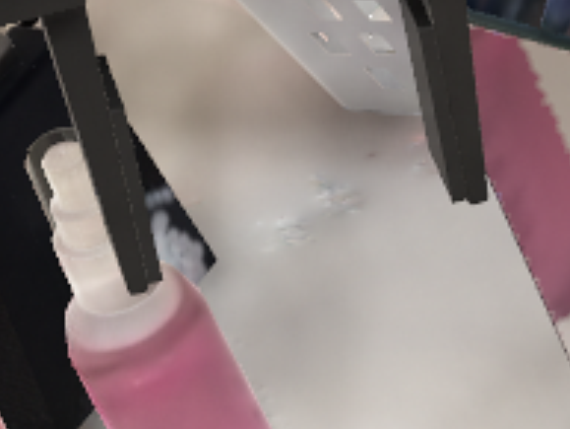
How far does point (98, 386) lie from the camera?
64.28 inches

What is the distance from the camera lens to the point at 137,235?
142.6 centimetres

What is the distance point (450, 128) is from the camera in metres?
1.43

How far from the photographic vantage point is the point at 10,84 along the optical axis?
5.676 feet

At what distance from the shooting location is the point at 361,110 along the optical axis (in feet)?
5.94

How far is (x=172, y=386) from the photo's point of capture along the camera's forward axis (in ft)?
5.35

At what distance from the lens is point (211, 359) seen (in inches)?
64.36

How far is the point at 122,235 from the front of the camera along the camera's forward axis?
4.673ft

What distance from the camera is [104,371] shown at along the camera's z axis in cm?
162.9
